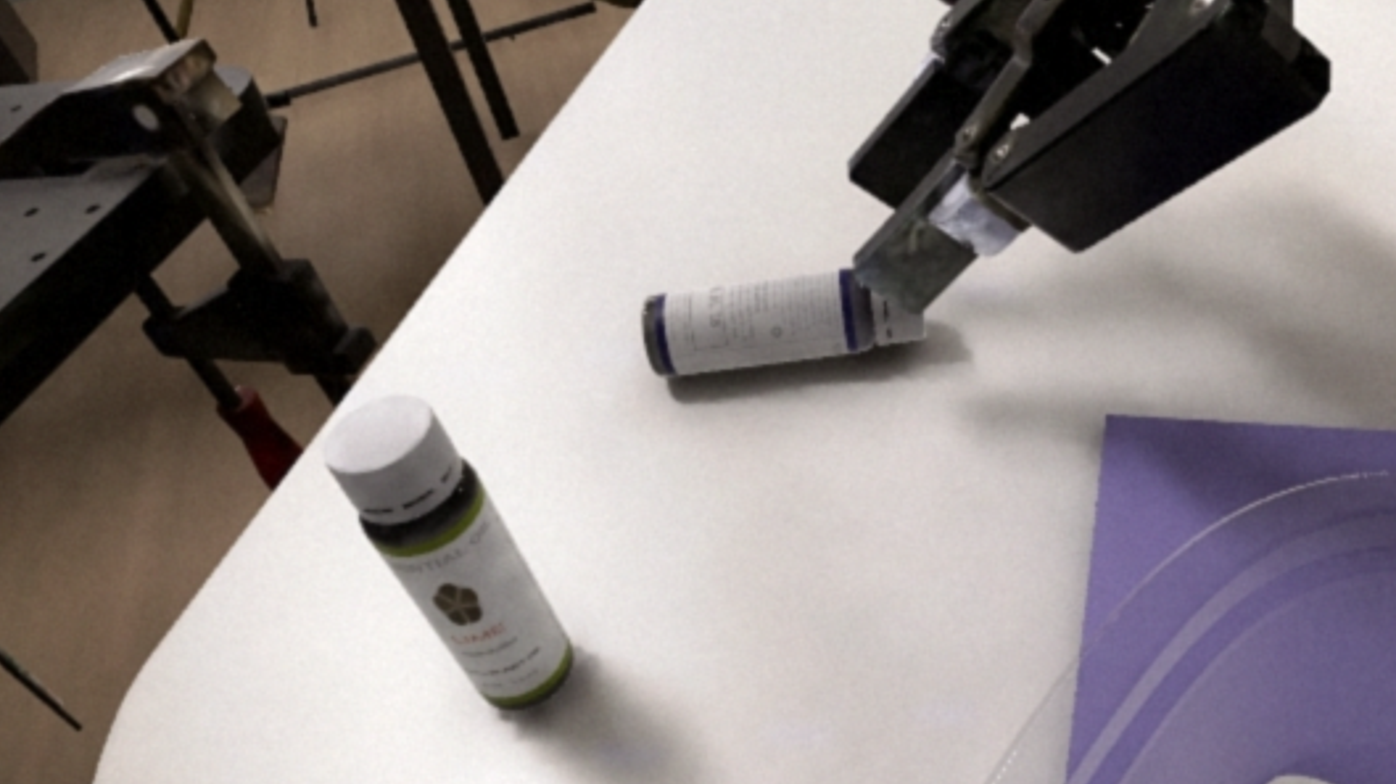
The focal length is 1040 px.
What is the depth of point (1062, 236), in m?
0.216
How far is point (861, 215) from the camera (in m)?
0.348
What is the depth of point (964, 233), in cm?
23.3
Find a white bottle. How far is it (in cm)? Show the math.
Location: (745, 331)
Endpoints: (644, 339), (873, 307)
Apparent size = sqrt((873 - 644)^2 + (339 - 307)^2) = 231 px
Physical size: about 6.4 cm
Depth = focal length * physical size / apparent size = 1040 * 6.4 / 231 = 28.8 cm
